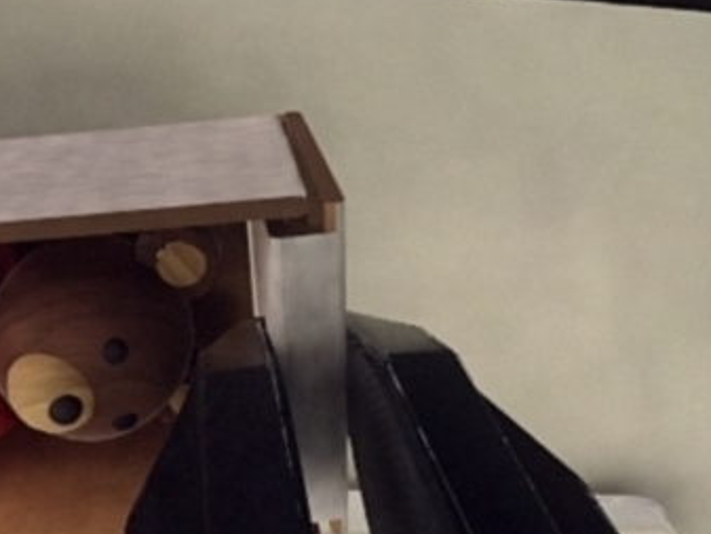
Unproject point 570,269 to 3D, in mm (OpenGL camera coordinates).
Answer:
(59, 0, -233)

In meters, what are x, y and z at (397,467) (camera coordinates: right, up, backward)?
(0.003, -0.019, -0.071)

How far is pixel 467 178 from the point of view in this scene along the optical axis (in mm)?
210

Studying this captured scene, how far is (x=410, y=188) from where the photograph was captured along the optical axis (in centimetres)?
20.8

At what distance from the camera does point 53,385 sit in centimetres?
8.5

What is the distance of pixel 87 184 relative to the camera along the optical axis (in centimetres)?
8.3

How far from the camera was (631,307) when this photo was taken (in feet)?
0.804

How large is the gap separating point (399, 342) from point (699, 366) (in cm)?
20.9

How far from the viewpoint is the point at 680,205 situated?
231mm

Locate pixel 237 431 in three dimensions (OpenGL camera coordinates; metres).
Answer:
(-0.012, -0.015, -0.065)

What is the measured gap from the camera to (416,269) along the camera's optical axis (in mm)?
220

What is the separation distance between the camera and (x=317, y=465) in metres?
0.097

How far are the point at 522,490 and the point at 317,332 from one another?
0.108 ft

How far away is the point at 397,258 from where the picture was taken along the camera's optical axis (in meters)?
0.217
